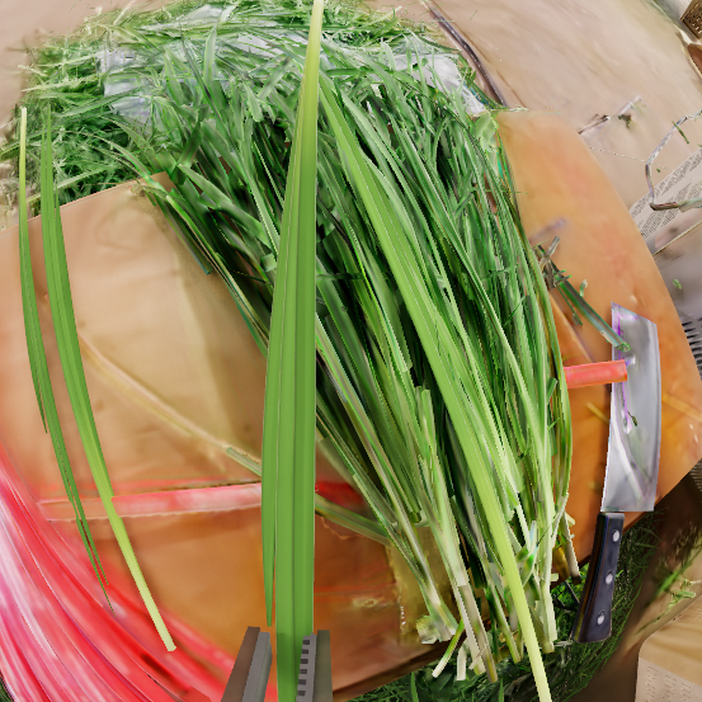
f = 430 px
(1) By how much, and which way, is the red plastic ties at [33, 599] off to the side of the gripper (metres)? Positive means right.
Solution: -0.166
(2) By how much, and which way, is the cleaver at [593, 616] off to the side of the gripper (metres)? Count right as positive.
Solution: 0.195
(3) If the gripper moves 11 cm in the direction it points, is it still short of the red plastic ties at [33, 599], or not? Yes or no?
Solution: No.
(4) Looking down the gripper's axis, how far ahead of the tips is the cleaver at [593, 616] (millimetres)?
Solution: 116
